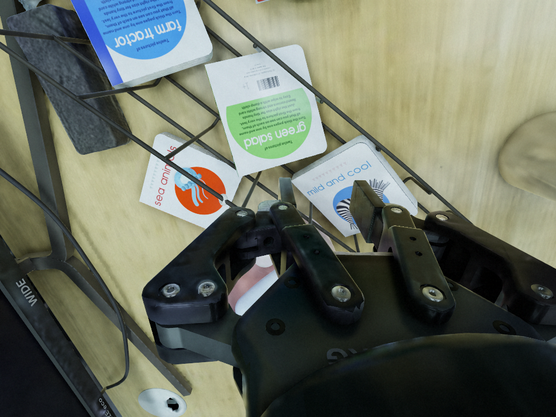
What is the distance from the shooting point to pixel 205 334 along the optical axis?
0.247 feet

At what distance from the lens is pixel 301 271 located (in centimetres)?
8.8

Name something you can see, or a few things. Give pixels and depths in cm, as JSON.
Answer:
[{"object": "black wire rack", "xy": [26, 63], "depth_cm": 17.5}]

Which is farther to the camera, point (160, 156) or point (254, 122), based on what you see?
point (254, 122)

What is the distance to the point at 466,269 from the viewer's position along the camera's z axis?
11.1cm

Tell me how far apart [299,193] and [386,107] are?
12.6cm

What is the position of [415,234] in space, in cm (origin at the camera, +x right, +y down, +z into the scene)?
(5.0, 1.0, 10.0)

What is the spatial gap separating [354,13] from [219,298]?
0.272 metres

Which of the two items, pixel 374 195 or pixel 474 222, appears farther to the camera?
pixel 474 222

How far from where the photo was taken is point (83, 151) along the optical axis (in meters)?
0.283

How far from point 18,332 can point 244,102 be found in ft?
1.164

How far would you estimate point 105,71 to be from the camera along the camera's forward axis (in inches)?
8.68

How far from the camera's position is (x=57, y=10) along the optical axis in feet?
0.763

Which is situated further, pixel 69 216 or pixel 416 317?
pixel 69 216

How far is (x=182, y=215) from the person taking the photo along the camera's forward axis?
32.8 cm

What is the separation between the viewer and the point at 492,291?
0.110 meters

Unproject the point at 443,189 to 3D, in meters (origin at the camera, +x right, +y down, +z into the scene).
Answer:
(0.187, -0.021, 0.308)

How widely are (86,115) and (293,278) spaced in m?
0.286
